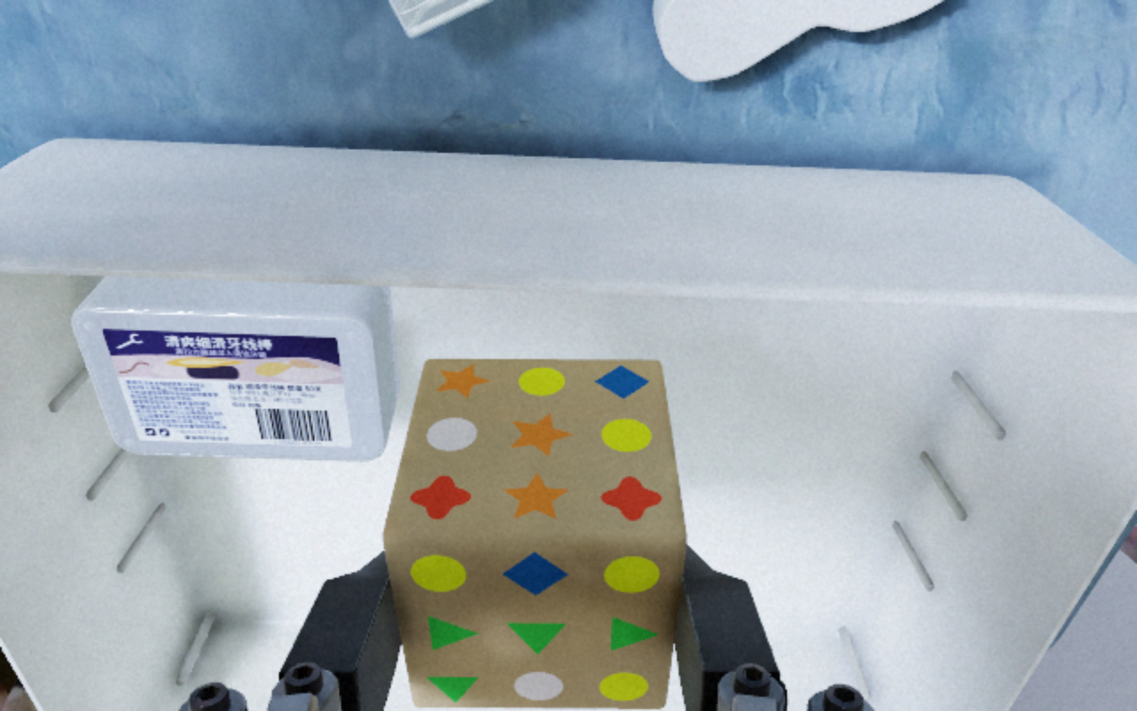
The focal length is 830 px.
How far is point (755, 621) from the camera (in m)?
0.145
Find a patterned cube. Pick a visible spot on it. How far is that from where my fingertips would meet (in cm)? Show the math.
Where the fingertips would meet: pixel (541, 533), depth: about 19.4 cm
Patterned cube: pixel (514, 468), depth: about 16.4 cm
Ahead = object depth - fingertip depth = 16.4 - 19.4 = -3.0 cm
Right of the fingertips: about -0.4 cm
Down from the fingertips: about -1.9 cm
Distance = sqrt(ahead^2 + right^2 + down^2) = sqrt((-3.0)^2 + (-0.4)^2 + (-1.9)^2) = 3.6 cm
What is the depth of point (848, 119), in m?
0.250
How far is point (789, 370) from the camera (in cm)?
30.2
